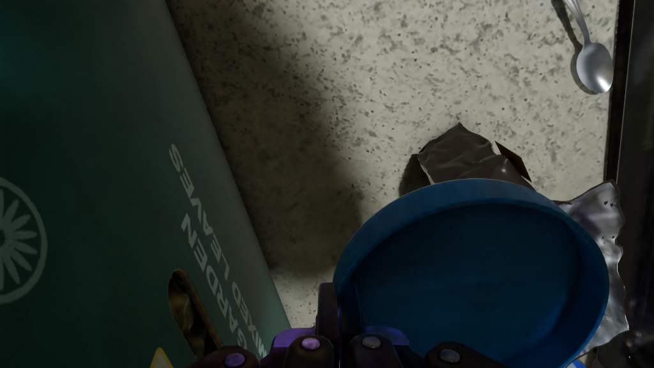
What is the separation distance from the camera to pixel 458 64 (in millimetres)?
355

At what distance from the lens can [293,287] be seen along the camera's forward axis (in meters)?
0.443

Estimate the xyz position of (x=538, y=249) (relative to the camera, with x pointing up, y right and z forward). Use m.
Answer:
(-0.024, 0.077, 0.140)

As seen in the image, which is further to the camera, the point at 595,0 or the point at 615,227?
the point at 595,0

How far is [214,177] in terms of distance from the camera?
320mm

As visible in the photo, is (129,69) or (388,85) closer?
(129,69)

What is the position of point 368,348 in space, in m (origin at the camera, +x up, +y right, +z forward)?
(-0.041, 0.010, 0.096)

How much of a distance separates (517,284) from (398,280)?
0.150 ft

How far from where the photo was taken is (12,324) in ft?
0.344

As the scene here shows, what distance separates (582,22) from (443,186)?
0.311 meters

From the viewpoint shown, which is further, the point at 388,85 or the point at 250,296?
the point at 388,85

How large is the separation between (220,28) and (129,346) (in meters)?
0.261

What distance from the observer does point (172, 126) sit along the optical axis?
25.8cm

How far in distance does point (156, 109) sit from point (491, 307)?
0.697 ft

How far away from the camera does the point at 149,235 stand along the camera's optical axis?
0.622 ft

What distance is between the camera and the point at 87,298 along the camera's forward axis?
0.136 m

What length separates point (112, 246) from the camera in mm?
158
